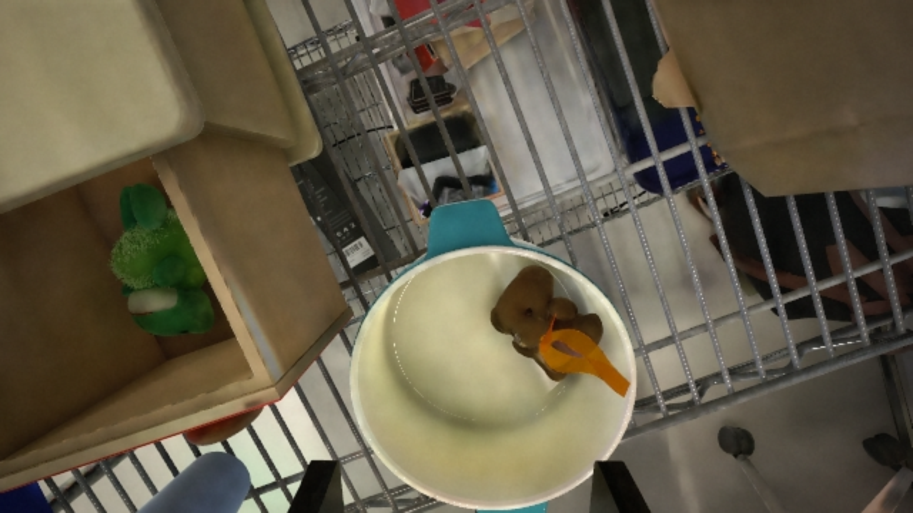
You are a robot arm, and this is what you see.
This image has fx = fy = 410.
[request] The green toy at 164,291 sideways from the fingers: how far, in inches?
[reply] left by 5.6 inches
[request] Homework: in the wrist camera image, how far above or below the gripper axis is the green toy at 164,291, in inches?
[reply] up by 1.0 inches
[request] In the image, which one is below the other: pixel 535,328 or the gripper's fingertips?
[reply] the gripper's fingertips
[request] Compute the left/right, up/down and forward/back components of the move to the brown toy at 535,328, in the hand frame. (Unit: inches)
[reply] right by 1.4 inches, up by 0.2 inches, forward by 3.4 inches
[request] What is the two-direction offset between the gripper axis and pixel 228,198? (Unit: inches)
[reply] left by 3.4 inches, up by 2.9 inches
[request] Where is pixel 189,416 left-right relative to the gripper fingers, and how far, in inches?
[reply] left by 3.7 inches
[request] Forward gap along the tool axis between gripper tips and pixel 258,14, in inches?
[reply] ~4.8 inches
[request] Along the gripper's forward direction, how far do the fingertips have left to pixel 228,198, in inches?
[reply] ~2.0 inches
